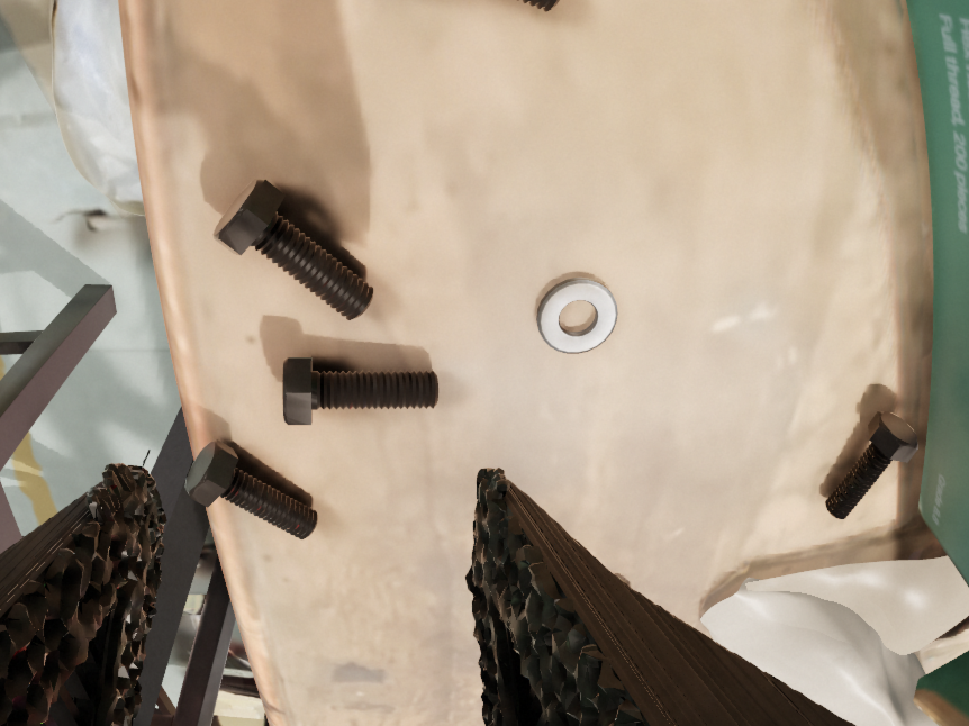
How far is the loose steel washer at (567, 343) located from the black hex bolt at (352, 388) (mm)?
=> 44
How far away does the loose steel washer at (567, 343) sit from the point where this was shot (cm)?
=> 13.6
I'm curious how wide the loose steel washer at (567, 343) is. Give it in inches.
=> 0.6
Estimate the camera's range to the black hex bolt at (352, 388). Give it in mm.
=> 134
